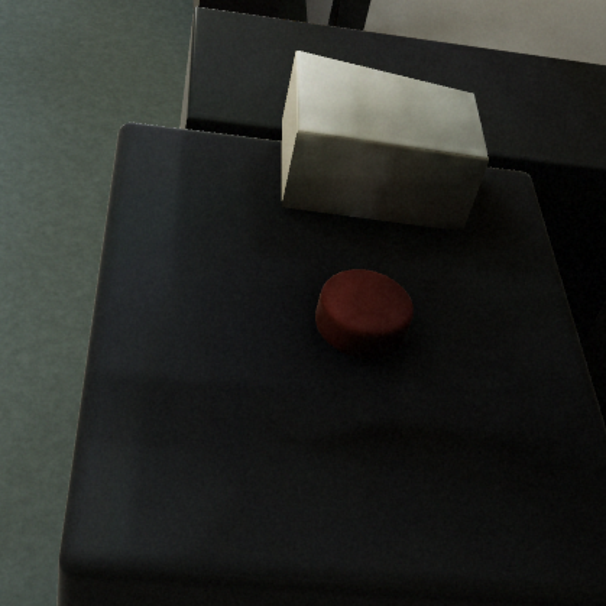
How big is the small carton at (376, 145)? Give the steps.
Actual span: about 11.9 cm
Opposite edges: (282, 127), (485, 168)
Span in pixels = sqrt((485 - 282)^2 + (168 - 127)^2) = 207 px
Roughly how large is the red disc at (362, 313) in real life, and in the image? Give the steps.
Actual span: about 4.7 cm
Opposite edges: (319, 299), (408, 329)
Span in pixels = sqrt((408 - 319)^2 + (329 - 299)^2) = 94 px
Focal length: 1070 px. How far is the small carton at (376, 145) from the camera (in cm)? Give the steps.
Distance = focal length * actual span / span in pixels = 1070 * 11.9 / 207 = 61.5 cm
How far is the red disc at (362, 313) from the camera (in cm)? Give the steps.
Distance = focal length * actual span / span in pixels = 1070 * 4.7 / 94 = 53.5 cm
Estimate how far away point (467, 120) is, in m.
0.601
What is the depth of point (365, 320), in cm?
52.6
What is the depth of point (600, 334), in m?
0.592
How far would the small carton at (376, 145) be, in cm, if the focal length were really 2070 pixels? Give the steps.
Distance = focal length * actual span / span in pixels = 2070 * 11.9 / 207 = 119.0 cm
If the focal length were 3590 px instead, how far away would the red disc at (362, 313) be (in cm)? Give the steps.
Distance = focal length * actual span / span in pixels = 3590 * 4.7 / 94 = 179.5 cm
